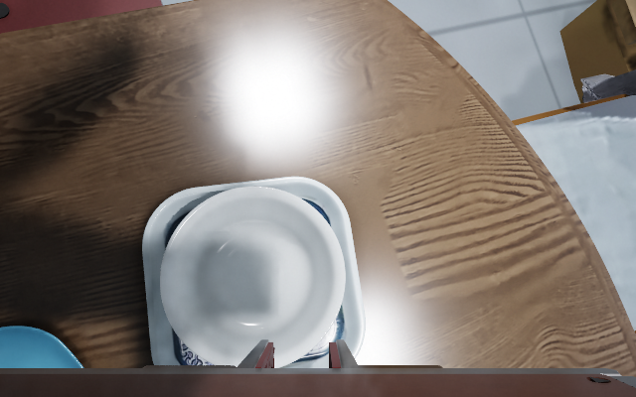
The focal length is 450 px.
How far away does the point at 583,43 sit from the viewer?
1236mm

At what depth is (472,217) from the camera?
38.2 cm

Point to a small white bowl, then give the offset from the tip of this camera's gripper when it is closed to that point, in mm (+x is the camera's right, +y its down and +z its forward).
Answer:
[288, 273], offset (-15, -15, 150)

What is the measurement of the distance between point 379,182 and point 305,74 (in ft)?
0.361

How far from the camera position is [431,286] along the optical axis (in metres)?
0.366

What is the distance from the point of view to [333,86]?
0.384m

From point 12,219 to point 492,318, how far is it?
1.232 feet

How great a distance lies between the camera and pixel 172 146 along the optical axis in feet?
1.163

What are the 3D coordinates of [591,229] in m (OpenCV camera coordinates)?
(0.463, 0.053, 0.763)

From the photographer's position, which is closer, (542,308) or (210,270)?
(210,270)

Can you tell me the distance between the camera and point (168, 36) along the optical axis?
1.215 feet

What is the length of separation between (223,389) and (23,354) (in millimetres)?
293

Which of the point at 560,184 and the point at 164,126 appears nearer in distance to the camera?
the point at 164,126

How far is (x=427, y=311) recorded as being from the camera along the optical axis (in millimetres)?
362

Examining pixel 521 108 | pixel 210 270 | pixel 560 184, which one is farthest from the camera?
pixel 521 108

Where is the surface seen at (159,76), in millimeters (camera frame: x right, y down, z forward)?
(-127, -98, 363)

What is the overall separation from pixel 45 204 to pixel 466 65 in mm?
1163

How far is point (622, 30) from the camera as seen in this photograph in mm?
1135
